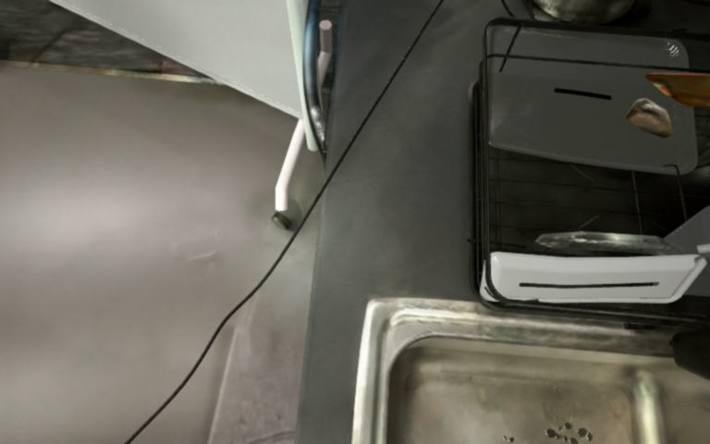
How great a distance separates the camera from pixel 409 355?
2.003 ft

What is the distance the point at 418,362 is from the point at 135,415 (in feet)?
3.278

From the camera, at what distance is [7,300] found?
1.346 metres

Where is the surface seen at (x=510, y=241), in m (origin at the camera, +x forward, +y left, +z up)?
(0.514, -0.175, -0.022)

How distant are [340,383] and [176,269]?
41.36 inches

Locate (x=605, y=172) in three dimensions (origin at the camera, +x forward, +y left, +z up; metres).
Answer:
(0.550, -0.300, 0.059)

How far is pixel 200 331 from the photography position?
1.333 metres

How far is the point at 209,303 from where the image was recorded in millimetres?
1360

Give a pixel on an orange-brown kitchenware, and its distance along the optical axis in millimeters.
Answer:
(691,93), 485 millimeters

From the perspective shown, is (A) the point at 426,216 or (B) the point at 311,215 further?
(B) the point at 311,215

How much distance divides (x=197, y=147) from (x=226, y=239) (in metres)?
0.342

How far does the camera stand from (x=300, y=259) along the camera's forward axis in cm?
141.2

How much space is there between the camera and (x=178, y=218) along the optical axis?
1.444 metres

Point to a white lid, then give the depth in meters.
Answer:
(574,270), 0.401 meters

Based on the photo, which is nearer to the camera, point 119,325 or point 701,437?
point 701,437

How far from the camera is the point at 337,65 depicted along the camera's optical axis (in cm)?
61.4

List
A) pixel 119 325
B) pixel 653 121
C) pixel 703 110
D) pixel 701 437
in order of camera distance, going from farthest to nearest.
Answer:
pixel 119 325, pixel 703 110, pixel 701 437, pixel 653 121

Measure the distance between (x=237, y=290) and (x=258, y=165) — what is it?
0.419 metres

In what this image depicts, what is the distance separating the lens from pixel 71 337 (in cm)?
131.7
